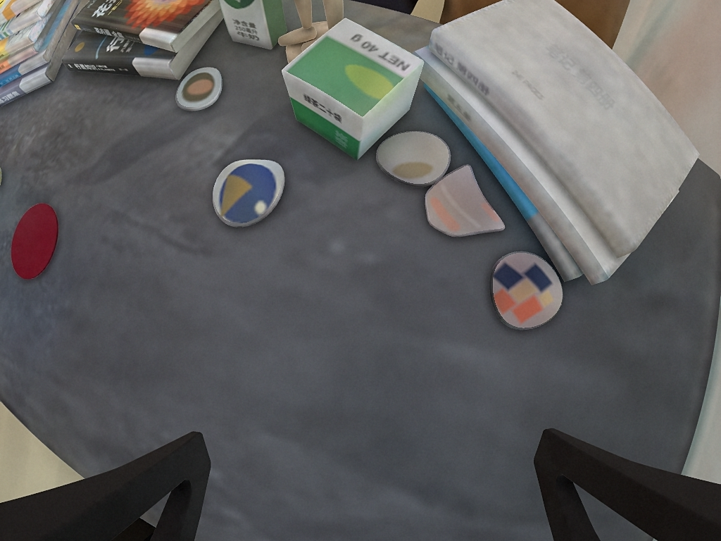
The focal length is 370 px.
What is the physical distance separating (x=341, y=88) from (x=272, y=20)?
159mm

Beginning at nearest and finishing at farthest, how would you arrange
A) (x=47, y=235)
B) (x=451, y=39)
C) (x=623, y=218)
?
(x=623, y=218)
(x=451, y=39)
(x=47, y=235)

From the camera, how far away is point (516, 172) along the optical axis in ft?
0.883

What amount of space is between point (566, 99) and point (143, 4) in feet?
1.531

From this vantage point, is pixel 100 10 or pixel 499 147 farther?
pixel 100 10

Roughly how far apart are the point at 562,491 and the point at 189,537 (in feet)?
0.336

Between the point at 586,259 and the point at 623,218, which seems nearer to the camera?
the point at 623,218

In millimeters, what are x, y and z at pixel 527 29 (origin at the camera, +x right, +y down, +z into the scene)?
(148, -214, 257)

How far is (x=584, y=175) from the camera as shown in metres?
0.231

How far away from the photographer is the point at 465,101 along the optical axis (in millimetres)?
269

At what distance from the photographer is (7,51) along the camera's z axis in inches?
11.43

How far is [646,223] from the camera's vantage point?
225 millimetres

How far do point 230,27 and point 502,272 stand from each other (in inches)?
14.47

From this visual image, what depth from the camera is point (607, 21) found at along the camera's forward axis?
1.879ft

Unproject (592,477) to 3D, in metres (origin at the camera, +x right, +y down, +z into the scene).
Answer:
(0.054, 0.048, 0.066)

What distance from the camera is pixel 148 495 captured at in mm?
62

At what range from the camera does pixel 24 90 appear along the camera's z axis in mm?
334
